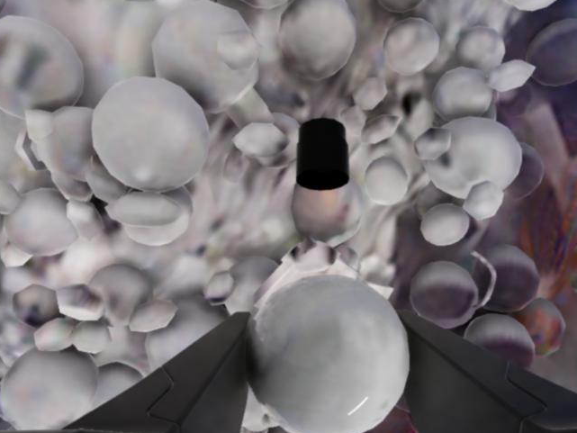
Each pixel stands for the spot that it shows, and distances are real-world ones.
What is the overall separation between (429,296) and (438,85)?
0.091 m

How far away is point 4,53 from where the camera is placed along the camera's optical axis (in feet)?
0.353

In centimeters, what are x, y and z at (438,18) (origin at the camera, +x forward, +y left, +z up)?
(17.4, -6.6, 8.7)

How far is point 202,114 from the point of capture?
0.114 metres

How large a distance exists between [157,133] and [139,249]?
6.1 centimetres

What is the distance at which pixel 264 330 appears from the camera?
86 millimetres

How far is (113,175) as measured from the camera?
0.110m

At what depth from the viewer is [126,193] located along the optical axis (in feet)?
0.463

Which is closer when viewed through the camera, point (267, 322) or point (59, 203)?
point (267, 322)

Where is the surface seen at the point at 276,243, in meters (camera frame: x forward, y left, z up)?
(0.163, 0.005, -0.011)

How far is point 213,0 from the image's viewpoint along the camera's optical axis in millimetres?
134

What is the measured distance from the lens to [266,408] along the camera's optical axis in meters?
0.084

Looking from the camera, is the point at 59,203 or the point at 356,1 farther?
the point at 356,1

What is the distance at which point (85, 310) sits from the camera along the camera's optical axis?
0.406 ft

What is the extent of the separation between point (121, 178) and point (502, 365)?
99 millimetres

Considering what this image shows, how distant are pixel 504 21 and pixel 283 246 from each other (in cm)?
15.3

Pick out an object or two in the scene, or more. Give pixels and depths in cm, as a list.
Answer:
- large grey ball (327, 387): 7.6 cm
